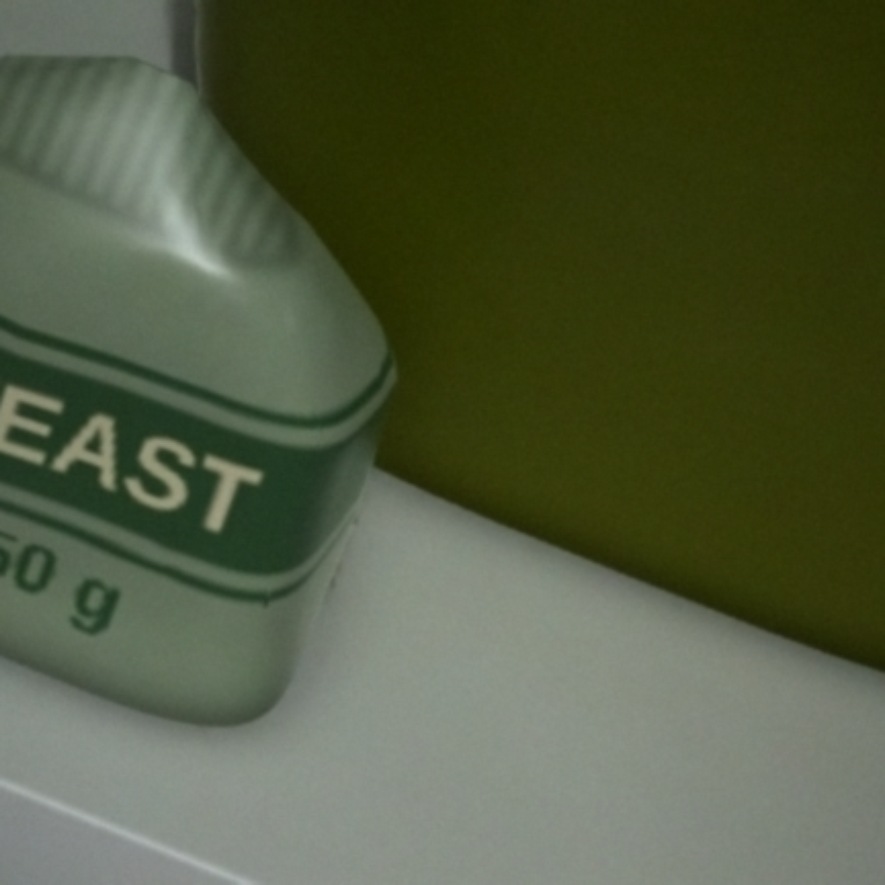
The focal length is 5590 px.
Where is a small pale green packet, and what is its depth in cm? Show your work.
Location: (78, 304)
Endpoints: (18, 663), (225, 131)
Span in the image = sqrt((225 - 18)**2 + (663 - 131)**2) = 571 px
Physical span ~ 6.0 cm
Depth = focal length * physical span / span in the image = 5590 * 6.0 / 571 = 58.7 cm
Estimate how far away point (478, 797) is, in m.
0.578
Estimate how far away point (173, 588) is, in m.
0.567
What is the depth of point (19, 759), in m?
0.560
